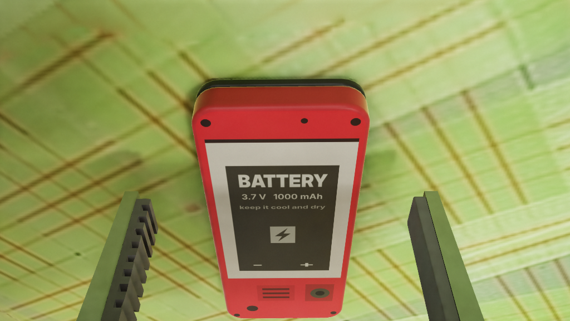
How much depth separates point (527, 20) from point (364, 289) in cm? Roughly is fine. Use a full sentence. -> The depth gap between point (527, 20) and the farther point (364, 289) is 9 centimetres.
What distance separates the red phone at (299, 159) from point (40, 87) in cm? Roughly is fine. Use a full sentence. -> The red phone at (299, 159) and point (40, 87) sit about 7 centimetres from each other.
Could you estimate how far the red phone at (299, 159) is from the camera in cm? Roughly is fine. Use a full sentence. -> The red phone at (299, 159) appears at a camera distance of 14 centimetres.
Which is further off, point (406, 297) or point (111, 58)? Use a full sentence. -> When point (406, 297) and point (111, 58) are compared by camera distance, the farther is point (406, 297).
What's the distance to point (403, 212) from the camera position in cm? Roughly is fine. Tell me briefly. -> Point (403, 212) appears at a camera distance of 18 centimetres.
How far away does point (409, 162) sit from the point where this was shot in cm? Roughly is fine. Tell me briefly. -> The camera's distance to point (409, 162) comes out to 16 centimetres.
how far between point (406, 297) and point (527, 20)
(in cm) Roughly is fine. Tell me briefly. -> The distance separating point (406, 297) and point (527, 20) is roughly 13 centimetres.
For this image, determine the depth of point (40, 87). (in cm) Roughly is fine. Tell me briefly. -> The camera sees point (40, 87) at a depth of 14 centimetres.
